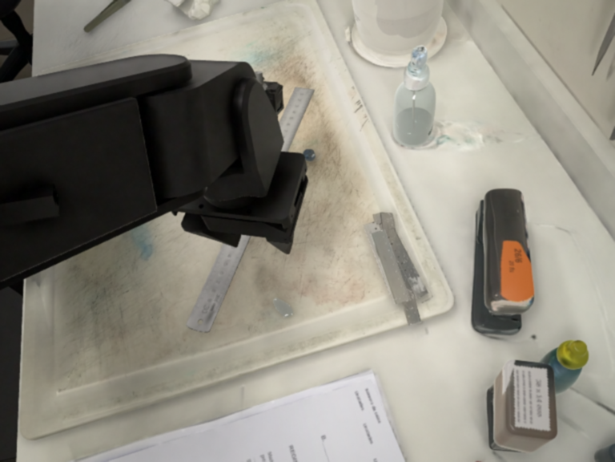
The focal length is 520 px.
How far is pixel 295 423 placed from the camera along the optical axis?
0.435 meters

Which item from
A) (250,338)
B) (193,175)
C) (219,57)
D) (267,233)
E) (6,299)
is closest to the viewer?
(193,175)

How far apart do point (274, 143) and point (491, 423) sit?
27.7cm

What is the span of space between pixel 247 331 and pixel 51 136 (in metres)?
0.296

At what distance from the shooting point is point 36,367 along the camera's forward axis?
49.2 cm

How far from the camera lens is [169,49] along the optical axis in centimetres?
71.3

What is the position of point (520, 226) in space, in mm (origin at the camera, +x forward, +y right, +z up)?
(447, 183, 4)

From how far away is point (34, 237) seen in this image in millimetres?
230

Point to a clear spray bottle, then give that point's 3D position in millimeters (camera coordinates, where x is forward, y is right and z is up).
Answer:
(410, 118), at (534, 106, 115)

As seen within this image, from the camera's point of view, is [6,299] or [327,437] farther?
[6,299]

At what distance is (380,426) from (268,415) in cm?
9.4

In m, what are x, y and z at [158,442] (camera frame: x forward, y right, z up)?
(0.445, -0.127, -0.180)

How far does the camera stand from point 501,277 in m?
0.422

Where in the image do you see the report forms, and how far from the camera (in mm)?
[104, 458], 444 mm

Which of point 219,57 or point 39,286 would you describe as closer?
point 39,286

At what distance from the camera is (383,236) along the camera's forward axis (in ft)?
1.666

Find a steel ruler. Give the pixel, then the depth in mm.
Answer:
(212, 292), 506 mm

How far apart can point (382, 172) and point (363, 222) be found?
66 mm

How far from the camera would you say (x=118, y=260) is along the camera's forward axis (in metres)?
0.543

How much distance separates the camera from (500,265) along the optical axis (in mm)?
428
